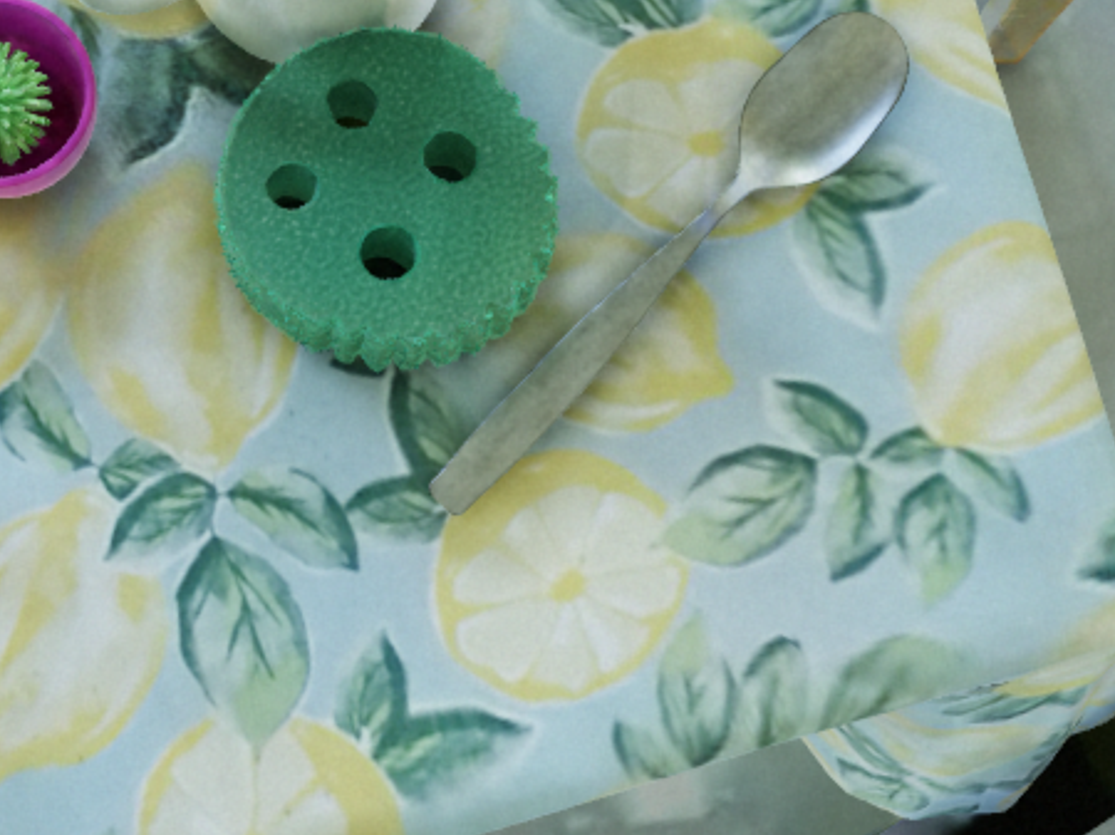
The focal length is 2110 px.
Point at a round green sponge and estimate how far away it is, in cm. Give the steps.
Position in the image: (462, 291)
Opposite edges: (250, 93), (525, 309)
Size in pixels = sqrt((525 - 250)**2 + (309 - 93)**2) = 350 px
Real size ~ 10.3 cm
Distance = focal length * real size / size in pixels = 2110 * 10.3 / 350 = 62.1 cm
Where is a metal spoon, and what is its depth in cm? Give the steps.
Position in the image: (796, 117)
Opposite edges: (431, 493), (894, 30)
Size in pixels = sqrt((894 - 431)**2 + (493 - 30)**2) = 655 px
Real size ~ 20.6 cm
Distance = focal length * real size / size in pixels = 2110 * 20.6 / 655 = 66.4 cm
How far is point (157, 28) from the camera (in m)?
0.65
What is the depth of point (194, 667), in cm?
62.0
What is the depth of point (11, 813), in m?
0.61
